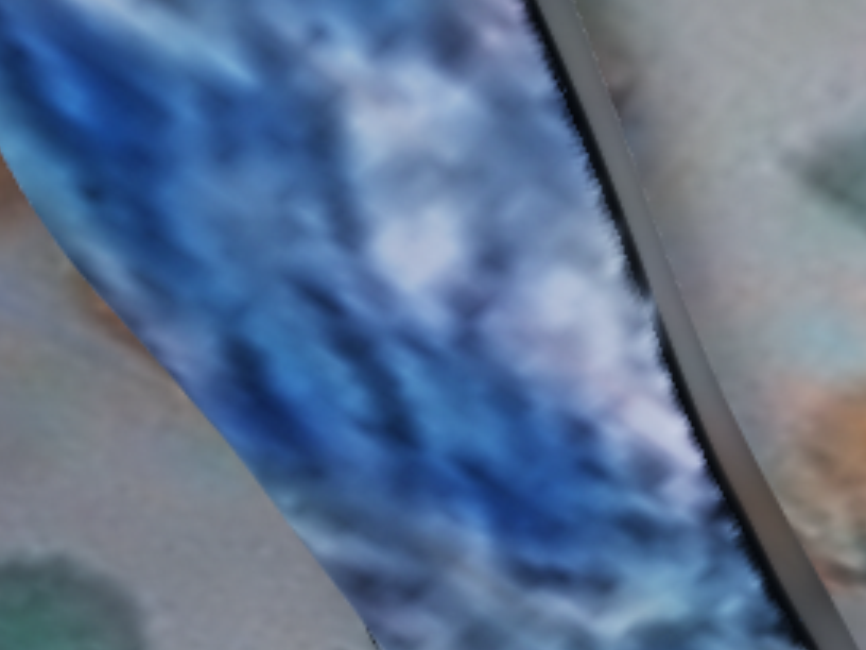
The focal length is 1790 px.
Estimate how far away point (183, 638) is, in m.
0.233
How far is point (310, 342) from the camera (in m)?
0.181
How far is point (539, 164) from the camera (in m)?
0.170
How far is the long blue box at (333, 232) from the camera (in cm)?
18.1
